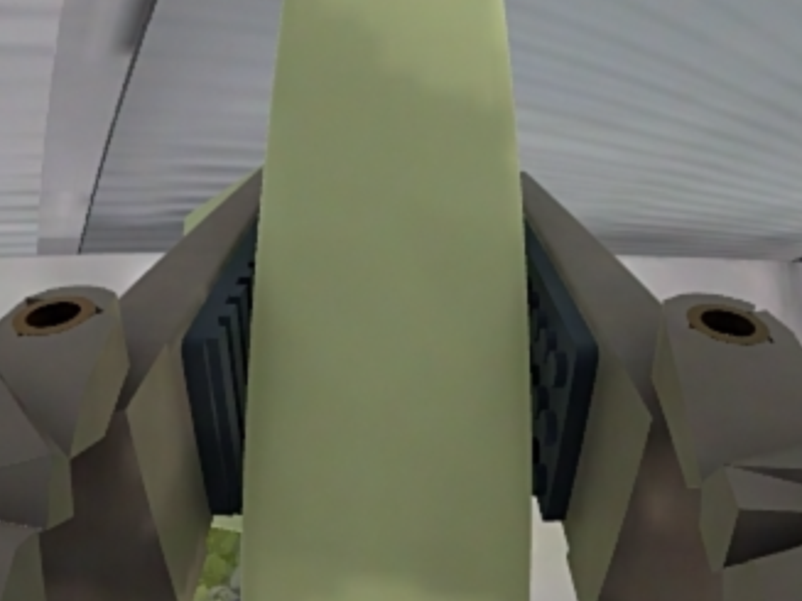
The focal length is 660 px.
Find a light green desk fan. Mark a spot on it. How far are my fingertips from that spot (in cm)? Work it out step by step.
Where the fingertips would meet: at (391, 235), depth ≈ 10.1 cm
Light green desk fan: at (364, 163), depth ≈ 6.5 cm
Forward = object depth − fingertip depth = 6.5 − 10.1 = -3.6 cm
Right of the fingertips ≈ -0.4 cm
Down from the fingertips ≈ -0.3 cm
Total distance = √(forward² + right² + down²) = √((-3.6)² + (-0.4)² + (-0.3)²) = 3.6 cm
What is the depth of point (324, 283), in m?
0.062
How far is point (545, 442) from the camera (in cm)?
5.5
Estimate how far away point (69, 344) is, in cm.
3.7
